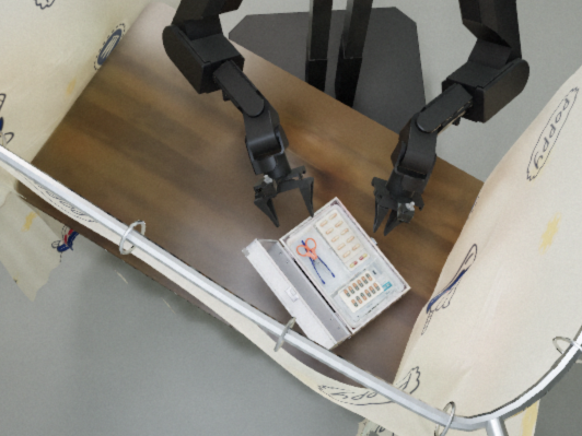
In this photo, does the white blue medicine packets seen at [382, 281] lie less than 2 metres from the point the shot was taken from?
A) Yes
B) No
A)
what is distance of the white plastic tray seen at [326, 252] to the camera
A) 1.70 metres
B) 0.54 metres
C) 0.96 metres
A)
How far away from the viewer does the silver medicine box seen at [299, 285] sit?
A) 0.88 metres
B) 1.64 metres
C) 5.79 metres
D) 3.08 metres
B)
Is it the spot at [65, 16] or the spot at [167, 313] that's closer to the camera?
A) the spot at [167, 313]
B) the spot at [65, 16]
B)
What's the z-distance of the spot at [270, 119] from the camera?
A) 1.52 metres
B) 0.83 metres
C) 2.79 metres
A)
